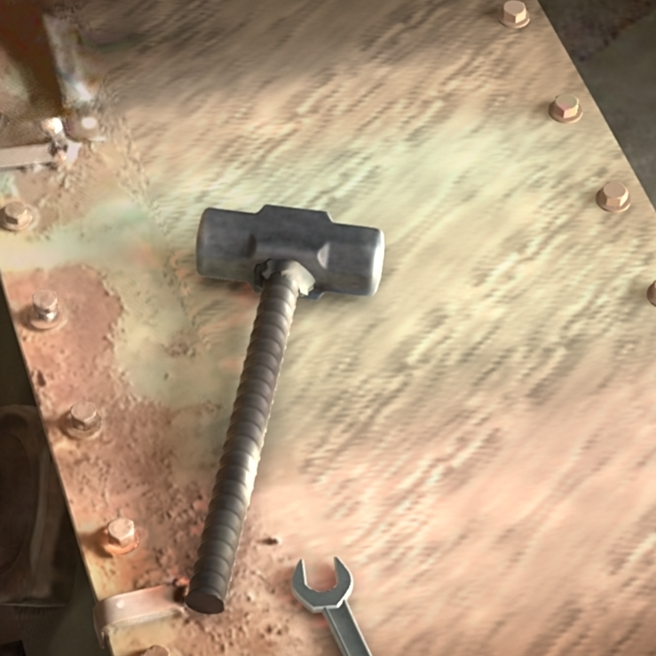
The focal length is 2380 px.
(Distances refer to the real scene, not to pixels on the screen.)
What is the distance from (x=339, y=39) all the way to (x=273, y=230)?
247 millimetres

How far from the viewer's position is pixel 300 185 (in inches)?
63.43

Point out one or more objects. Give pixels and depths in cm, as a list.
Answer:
- sledgehammer (295,248): 150.8 cm

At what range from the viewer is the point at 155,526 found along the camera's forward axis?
1419 millimetres

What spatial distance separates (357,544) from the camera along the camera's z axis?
4.636 feet

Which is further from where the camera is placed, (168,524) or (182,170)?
(182,170)

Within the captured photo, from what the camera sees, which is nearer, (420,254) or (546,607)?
(546,607)

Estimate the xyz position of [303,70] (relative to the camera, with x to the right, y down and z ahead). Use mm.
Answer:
(-18, -183, 1690)

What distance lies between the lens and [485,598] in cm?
139.0

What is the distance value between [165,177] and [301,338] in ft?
0.560

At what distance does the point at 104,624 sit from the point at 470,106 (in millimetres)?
500

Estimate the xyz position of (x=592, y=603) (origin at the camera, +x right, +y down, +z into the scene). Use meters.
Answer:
(0.155, 0.161, 1.390)

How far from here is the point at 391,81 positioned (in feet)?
5.525

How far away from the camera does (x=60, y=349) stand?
1510mm

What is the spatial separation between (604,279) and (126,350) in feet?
1.040

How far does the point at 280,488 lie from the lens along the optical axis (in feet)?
4.723

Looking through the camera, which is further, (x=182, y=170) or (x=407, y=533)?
(x=182, y=170)

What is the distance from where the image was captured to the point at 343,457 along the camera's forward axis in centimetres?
145.7
